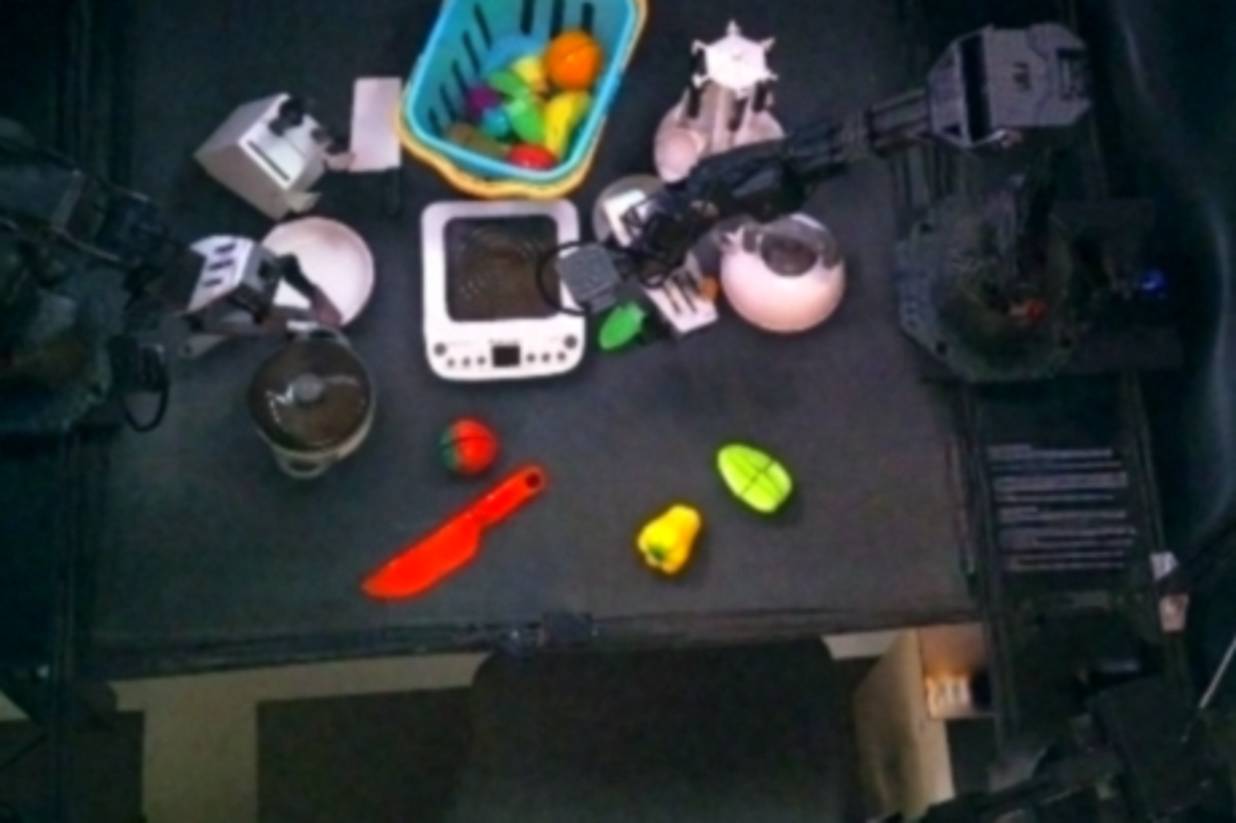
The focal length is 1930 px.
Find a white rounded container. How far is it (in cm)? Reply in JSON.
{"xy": [765, 298], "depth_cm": 190.0}
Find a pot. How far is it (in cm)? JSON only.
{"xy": [306, 462], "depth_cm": 179.2}
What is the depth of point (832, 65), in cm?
206.6
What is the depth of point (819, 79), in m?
2.058
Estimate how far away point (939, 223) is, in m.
1.969
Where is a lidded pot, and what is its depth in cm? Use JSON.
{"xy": [296, 408], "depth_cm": 178.8}
